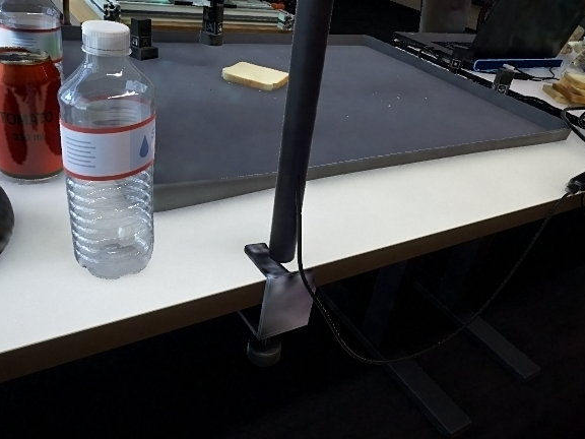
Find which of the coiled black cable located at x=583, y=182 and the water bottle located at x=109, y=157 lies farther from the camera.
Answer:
the coiled black cable
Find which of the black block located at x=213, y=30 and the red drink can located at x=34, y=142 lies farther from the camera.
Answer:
the black block
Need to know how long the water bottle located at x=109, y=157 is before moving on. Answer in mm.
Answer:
185 millimeters
